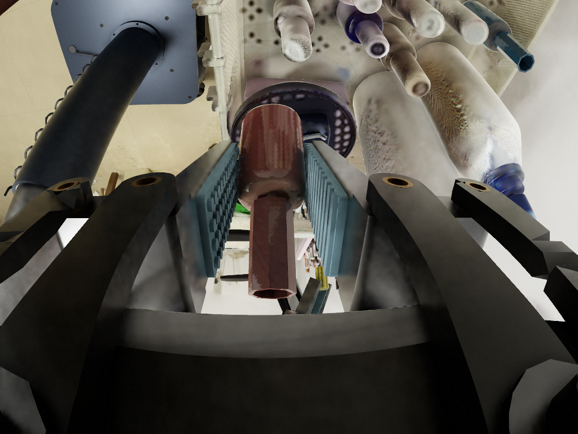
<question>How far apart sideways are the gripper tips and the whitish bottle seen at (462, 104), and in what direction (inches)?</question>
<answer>right by 4.9</answer>
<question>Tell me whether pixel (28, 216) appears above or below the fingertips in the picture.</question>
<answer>below</answer>
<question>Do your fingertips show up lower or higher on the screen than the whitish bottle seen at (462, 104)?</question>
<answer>lower</answer>
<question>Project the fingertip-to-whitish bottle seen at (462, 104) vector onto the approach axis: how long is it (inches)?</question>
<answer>1.9</answer>
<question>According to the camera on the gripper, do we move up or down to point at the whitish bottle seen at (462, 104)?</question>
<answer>up</answer>
